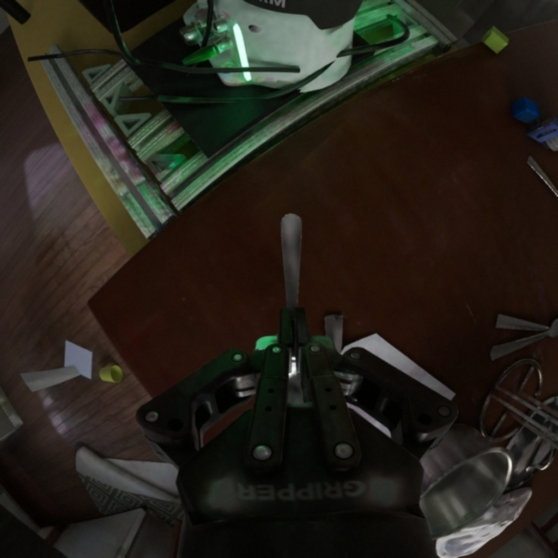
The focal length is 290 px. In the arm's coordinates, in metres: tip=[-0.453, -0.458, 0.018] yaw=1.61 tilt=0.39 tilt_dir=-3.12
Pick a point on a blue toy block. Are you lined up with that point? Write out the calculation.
Blue toy block: pixel (528, 110)
Going straight down, the gripper lands at: (286, 297)
Gap right in the picture ≈ 0.328 m
Gap up in the picture ≈ 0.245 m
Picture right, in the arm's axes = (cos(yaw), sin(yaw)) = (cos(1.61), sin(1.61)) = (-0.039, 0.999)
Picture up, in the arm's axes = (-sin(yaw), cos(yaw)) = (-0.999, -0.039)
Move = gap right * picture right + gap up * picture up = 0.328 * (-0.039, 0.999) + 0.245 * (-0.999, -0.039) = (-0.258, 0.318) m
New position = tip + move = (-0.453, -0.458) + (-0.258, 0.318) = (-0.711, -0.140) m
Distance to move = sqrt((-0.258)^2 + 0.318^2) = 0.409 m
Lined up (within 0.02 m)? 0.409 >= 0.02, so no
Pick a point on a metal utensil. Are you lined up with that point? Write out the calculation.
Metal utensil: pixel (503, 350)
Going straight down, the gripper lands at: (286, 297)
Gap right in the picture ≈ 0.277 m
Gap up in the picture ≈ -0.073 m
Picture right, in the arm's axes = (cos(yaw), sin(yaw)) = (cos(1.61), sin(1.61)) = (-0.039, 0.999)
Picture up, in the arm's axes = (-sin(yaw), cos(yaw)) = (-0.999, -0.039)
Move = gap right * picture right + gap up * picture up = 0.277 * (-0.039, 0.999) + (-0.073) * (-0.999, -0.039) = (0.062, 0.280) m
New position = tip + move = (-0.453, -0.458) + (0.062, 0.280) = (-0.391, -0.178) m
Distance to move = sqrt(0.062^2 + 0.280^2) = 0.287 m
Lined up (within 0.02 m)? 0.287 >= 0.02, so no
